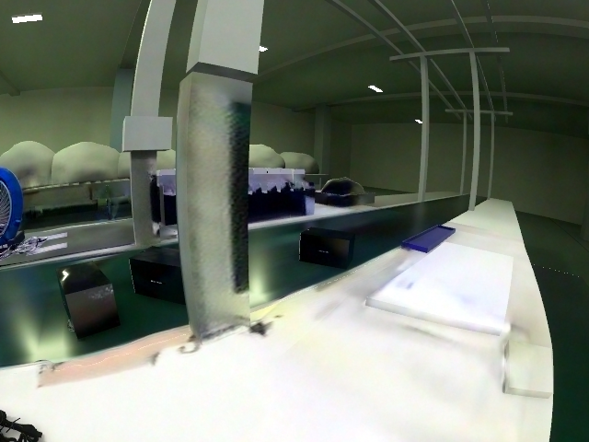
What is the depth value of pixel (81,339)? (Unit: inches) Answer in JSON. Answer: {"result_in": 9.3}
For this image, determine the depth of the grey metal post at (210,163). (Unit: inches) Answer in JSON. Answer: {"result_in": 9.9}
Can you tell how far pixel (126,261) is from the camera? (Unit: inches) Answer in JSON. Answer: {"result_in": 20.1}
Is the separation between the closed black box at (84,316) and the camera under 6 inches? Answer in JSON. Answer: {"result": false}
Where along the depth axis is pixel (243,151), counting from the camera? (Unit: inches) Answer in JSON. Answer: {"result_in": 10.9}
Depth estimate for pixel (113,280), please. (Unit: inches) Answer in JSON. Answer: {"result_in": 16.3}
